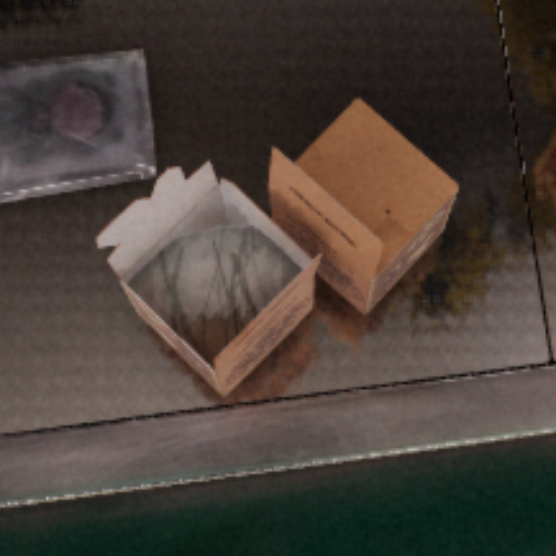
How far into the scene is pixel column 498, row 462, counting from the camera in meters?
0.896m

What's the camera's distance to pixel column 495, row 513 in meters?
0.890m

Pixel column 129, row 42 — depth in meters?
0.952m

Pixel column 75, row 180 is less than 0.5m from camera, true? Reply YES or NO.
NO

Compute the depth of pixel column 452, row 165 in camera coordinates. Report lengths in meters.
0.932m

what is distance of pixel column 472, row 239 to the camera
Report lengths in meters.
0.923m

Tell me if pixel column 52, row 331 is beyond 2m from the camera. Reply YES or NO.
NO

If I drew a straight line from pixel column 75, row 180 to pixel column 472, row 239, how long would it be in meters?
0.236m

